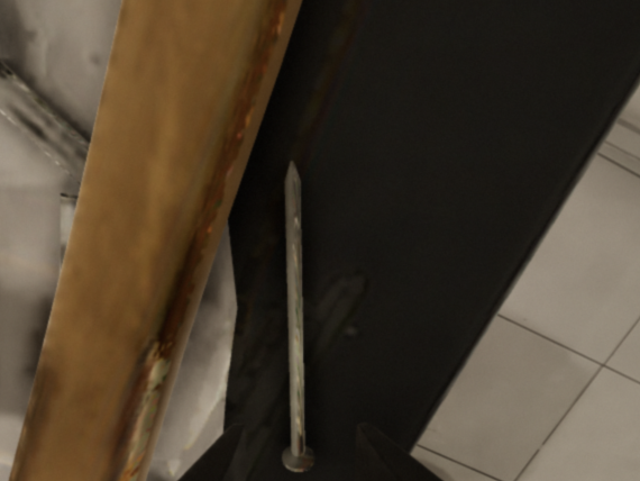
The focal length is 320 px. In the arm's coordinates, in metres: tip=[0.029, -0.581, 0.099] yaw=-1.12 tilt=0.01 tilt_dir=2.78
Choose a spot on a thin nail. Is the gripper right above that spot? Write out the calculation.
Thin nail: pixel (296, 456)
Spot straight below the gripper: (297, 393)
Offset right in the picture ≈ 0.000 m
Offset up in the picture ≈ -0.021 m
Picture right, in the arm's axes = (cos(yaw), sin(yaw)) = (cos(-1.12), sin(-1.12)) = (0.436, -0.900)
Picture up, in the arm's axes = (-sin(yaw), cos(yaw)) = (0.900, 0.436)
Move = offset right × picture right + offset up × picture up = 0.000 × (0.436, -0.900) + (-0.021) × (0.900, 0.436) = (-0.019, -0.009) m
Target = tip + move = (0.029, -0.581) + (-0.019, -0.009) = (0.010, -0.590) m
Length of the move = √((-0.019)² + (-0.009)²) = 0.021 m
Lined up (within 0.02 m)? 0.021 ≥ 0.02, so no
